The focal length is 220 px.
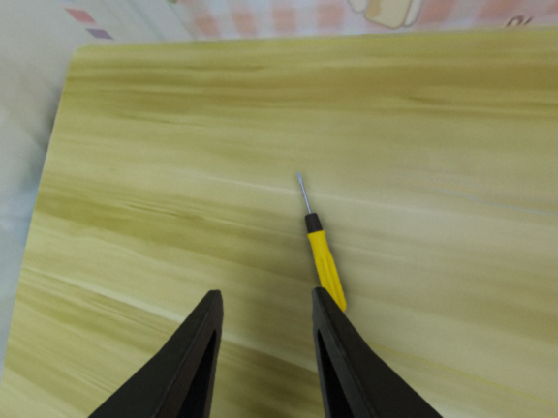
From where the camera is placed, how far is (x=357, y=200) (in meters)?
0.224

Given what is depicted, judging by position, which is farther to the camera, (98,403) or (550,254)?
(98,403)

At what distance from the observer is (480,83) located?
0.215 m

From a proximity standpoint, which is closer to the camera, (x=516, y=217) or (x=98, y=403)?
(x=516, y=217)

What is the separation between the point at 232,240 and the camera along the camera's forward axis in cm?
24.6

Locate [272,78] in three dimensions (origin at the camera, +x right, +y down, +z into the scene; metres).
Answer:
(-0.009, -0.153, 0.257)

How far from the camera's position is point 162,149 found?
279mm

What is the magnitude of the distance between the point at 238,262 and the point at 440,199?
206 mm

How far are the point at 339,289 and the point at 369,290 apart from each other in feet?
0.099

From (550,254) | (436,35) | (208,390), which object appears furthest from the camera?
(436,35)

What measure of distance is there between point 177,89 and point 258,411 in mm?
387

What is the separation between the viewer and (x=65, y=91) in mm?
329

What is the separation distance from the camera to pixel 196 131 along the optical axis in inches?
10.67

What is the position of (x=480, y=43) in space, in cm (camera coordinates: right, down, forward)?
(18.7, -15.5, 21.8)

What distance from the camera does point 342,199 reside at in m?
0.227

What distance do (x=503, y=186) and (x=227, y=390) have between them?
0.327 meters

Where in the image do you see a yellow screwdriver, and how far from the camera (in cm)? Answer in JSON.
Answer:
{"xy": [322, 256], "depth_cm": 20.9}

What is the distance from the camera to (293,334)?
0.729ft
